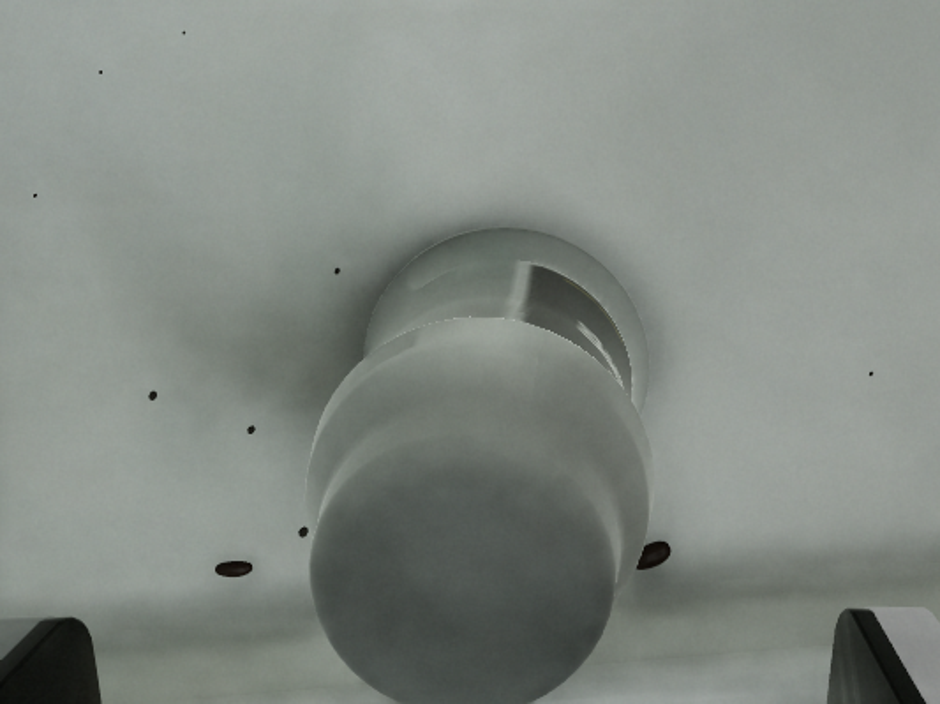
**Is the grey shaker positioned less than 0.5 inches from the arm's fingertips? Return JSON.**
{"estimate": false}

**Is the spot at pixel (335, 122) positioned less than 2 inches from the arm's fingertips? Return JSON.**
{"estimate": false}

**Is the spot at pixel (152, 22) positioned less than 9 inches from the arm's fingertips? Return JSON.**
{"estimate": true}

